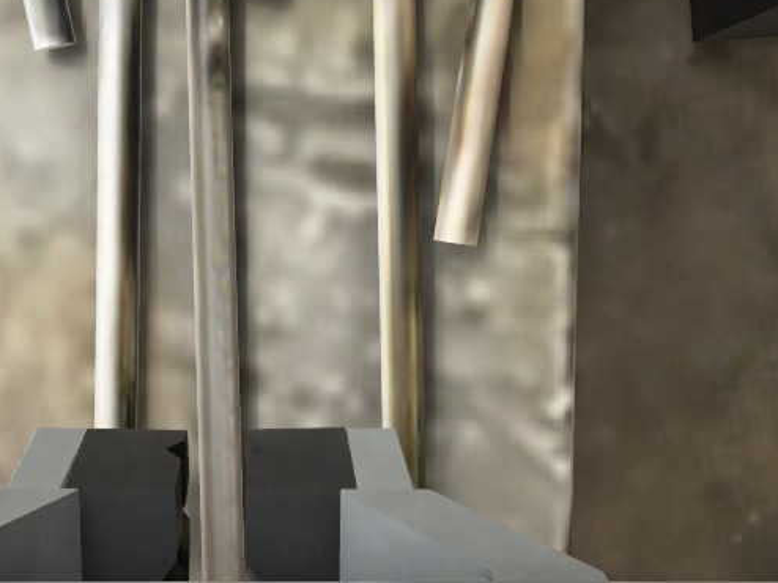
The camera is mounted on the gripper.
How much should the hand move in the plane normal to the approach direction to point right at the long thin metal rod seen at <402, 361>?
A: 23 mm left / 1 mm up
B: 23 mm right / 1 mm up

B: 23 mm right / 1 mm up

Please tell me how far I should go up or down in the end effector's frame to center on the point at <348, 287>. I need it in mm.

9 mm up

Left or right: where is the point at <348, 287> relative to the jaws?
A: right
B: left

A: right

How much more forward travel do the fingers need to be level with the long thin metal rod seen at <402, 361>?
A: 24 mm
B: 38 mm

B: 38 mm

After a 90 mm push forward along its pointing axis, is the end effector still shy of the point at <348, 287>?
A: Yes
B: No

B: No

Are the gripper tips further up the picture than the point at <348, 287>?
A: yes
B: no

B: no

